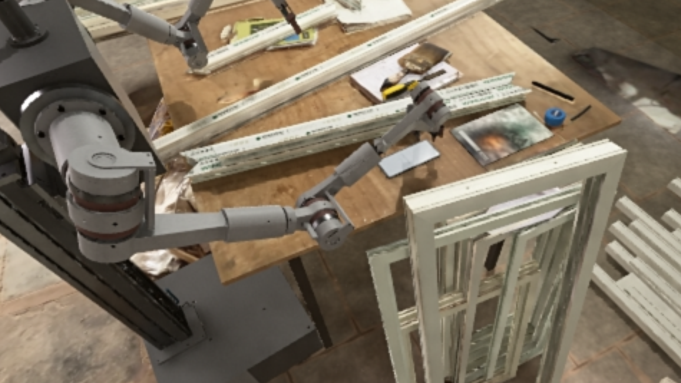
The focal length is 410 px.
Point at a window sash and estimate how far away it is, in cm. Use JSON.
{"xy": [402, 250], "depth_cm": 95.9}
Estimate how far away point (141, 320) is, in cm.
134.0
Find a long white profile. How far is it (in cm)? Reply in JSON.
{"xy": [204, 126], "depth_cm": 126.9}
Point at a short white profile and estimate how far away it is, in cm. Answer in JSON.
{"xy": [267, 39], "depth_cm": 156.6}
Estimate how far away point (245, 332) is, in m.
1.550
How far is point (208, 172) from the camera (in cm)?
117.8
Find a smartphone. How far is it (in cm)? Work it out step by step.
Location: (410, 152)
Endpoints: (381, 170), (434, 146)
Size in the image = √((434 − 381)² + (170 − 146)²) = 58 px
Actual size ≈ 18.1 cm
Distance = focal length × actual size / size in the image = 410 × 18.1 / 58 = 127.9 cm
